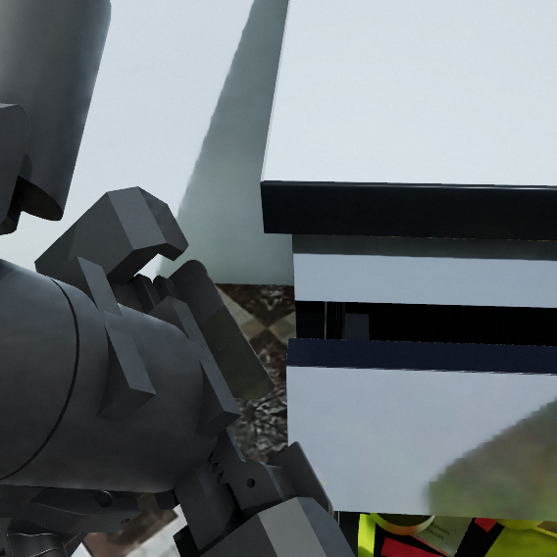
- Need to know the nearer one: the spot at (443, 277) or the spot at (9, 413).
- the spot at (9, 413)
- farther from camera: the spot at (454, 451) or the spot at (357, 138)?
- the spot at (454, 451)
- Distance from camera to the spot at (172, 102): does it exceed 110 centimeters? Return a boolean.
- false
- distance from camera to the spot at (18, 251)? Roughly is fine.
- 97 centimeters
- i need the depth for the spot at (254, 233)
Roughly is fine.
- 91 centimeters
